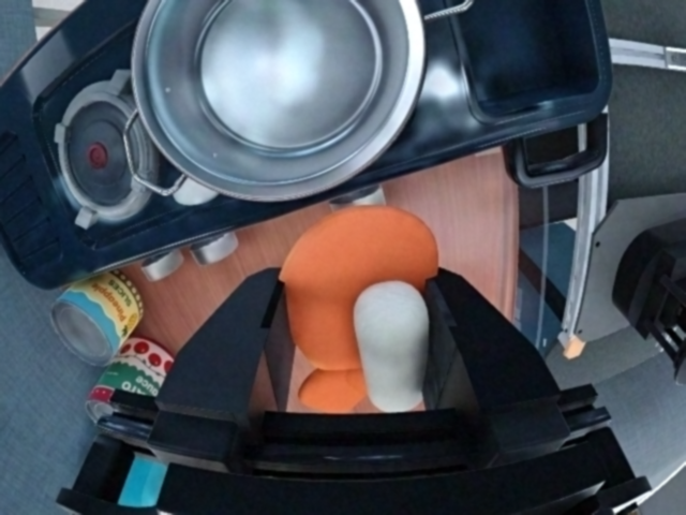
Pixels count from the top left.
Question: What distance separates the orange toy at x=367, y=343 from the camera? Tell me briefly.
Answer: 64 mm.

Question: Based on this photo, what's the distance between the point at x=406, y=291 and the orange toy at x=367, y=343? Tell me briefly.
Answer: Around 13 mm, point to point.

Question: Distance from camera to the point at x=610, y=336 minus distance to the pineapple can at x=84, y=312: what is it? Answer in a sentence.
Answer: It's 134 mm deeper.

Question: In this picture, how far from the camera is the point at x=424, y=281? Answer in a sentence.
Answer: The depth is 76 mm.

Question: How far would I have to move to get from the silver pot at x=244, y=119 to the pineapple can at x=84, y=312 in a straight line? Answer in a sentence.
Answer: They're about 176 mm apart.

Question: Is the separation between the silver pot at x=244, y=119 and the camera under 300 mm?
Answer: Yes

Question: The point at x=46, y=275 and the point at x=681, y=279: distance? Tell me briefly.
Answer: About 531 mm apart.

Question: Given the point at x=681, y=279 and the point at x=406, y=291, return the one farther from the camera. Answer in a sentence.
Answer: The point at x=681, y=279 is more distant.

